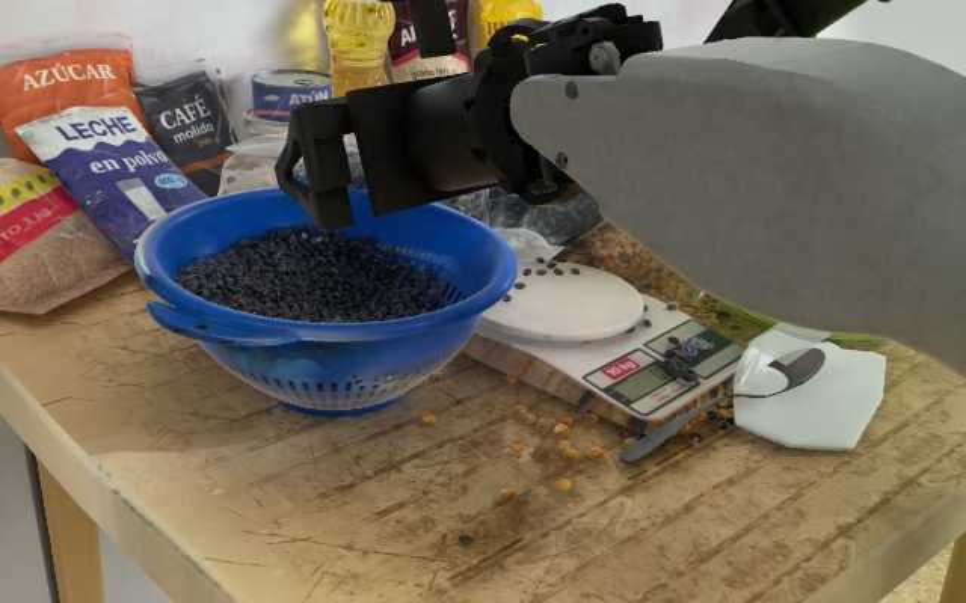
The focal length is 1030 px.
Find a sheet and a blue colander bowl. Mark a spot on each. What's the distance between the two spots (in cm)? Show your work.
Sheet: at (832, 391), depth ≈ 75.6 cm
Blue colander bowl: at (453, 269), depth ≈ 80.6 cm
Difference across the image ≈ 29.4 cm
Depth difference = 80.6 − 75.6 = 5.0 cm
Straight-line distance = √(difference across the image² + depth difference²) = √(29.4² + 5.0²) = 29.8 cm
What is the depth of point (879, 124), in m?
0.331
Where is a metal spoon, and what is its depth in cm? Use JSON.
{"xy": [794, 373], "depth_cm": 76.0}
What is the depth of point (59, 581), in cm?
104.5
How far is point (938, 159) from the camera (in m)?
0.324
